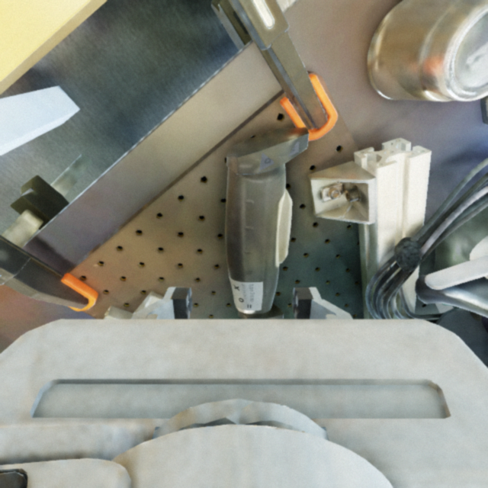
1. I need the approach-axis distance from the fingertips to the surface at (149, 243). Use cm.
7.4 cm.
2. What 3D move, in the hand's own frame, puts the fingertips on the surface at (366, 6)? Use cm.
Right: 8.4 cm, up: 18.3 cm, forward: 6.9 cm.
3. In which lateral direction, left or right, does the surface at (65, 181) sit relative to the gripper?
Left.
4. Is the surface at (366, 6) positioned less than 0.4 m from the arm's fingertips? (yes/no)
Yes.
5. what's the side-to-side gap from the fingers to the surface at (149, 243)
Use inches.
Left: 3.3 in.
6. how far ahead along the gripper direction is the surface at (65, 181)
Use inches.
6.9 in.
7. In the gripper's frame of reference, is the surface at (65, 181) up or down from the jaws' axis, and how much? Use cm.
Up: 4.9 cm.
